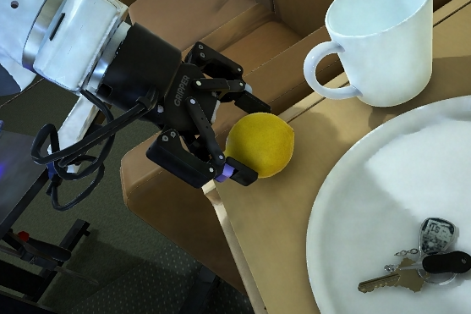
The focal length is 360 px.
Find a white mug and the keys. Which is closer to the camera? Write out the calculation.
White mug: at (386, 54), depth ≈ 31.7 cm
Keys: at (435, 228), depth ≈ 28.6 cm
Comparison: 28.6 < 31.7
Closer: keys
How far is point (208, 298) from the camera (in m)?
1.143
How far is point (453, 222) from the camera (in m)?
0.286
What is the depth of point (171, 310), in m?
1.238
